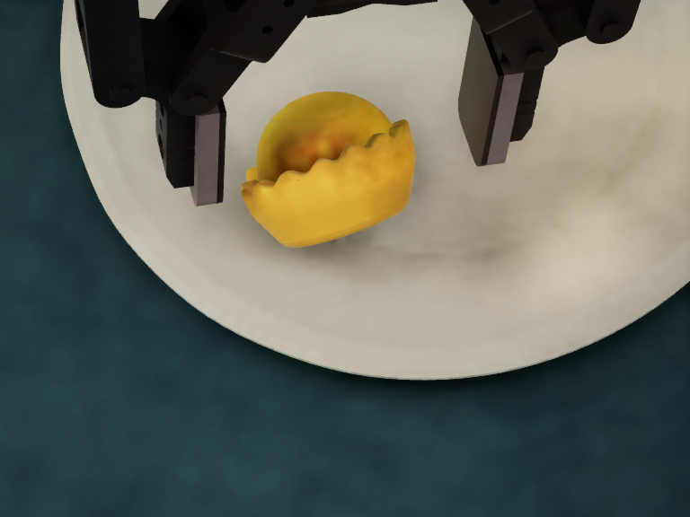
**does the surface at [686, 199] exceed 47 in in distance from the camera
Options: Yes | No**
No

**What's the camera's distance to the surface at [341, 2]?
Options: 21.0 in | 41.5 in**
21.0 in

**The surface at [671, 159] — depth?
Options: 24.2 in | 41.0 in**
24.2 in

**What depth would a depth sensor at the camera report for the surface at [664, 400]?
Options: 45.6 in | 23.6 in**
23.6 in

**What distance is the surface at [512, 25] from the camera at?
Options: 21.7 in | 35.2 in | 13.4 in**
21.7 in

**Estimate the distance from the camera to the surface at [201, 4].
Options: 36.7 in | 21.6 in | 12.7 in**
21.6 in

